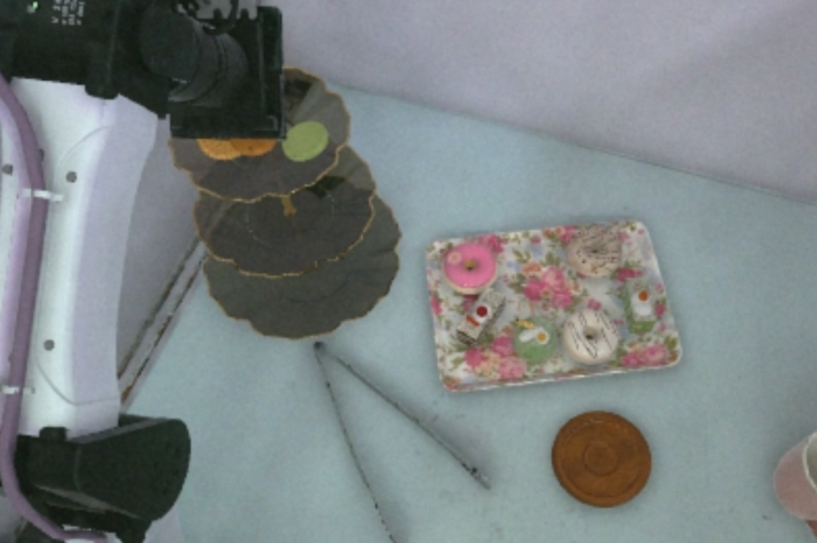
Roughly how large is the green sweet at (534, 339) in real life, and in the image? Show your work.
Real size: about 5.5 cm
Edges: (534, 317), (534, 362)
Apparent size = 362 - 317 = 45 px
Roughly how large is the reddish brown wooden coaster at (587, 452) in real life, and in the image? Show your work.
Real size: about 11.4 cm
Edges: (551, 459), (650, 459)
Apparent size = 650 - 551 = 99 px
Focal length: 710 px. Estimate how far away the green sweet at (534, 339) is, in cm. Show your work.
Depth = focal length * real size / apparent size = 710 * 5.5 / 45 = 86.8 cm
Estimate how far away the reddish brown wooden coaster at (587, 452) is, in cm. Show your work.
Depth = focal length * real size / apparent size = 710 * 11.4 / 99 = 81.8 cm
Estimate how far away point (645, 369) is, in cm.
86.9
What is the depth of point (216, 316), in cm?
89.1
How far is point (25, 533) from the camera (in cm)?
78.6
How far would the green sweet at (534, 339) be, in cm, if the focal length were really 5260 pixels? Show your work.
Depth = focal length * real size / apparent size = 5260 * 5.5 / 45 = 642.9 cm
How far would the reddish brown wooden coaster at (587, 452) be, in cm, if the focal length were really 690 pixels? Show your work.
Depth = focal length * real size / apparent size = 690 * 11.4 / 99 = 79.5 cm
